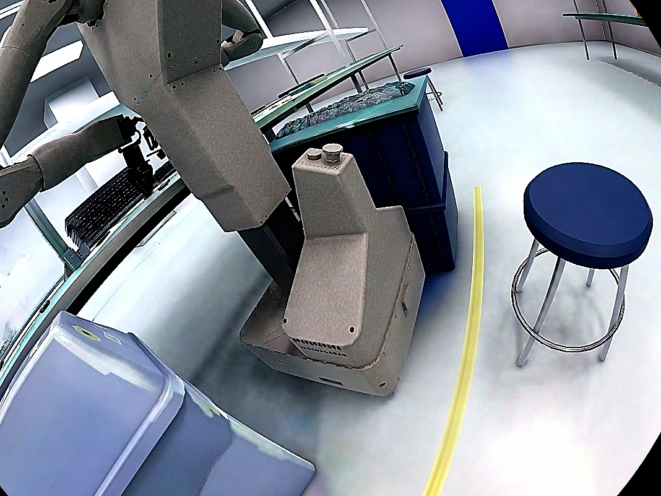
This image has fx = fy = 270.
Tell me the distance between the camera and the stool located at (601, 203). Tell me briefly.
The depth is 338 mm.

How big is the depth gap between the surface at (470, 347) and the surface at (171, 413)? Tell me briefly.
448 mm.

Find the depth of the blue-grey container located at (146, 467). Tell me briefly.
I'd estimate 234 mm.

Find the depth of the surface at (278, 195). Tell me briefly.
Somewhere near 681 mm.

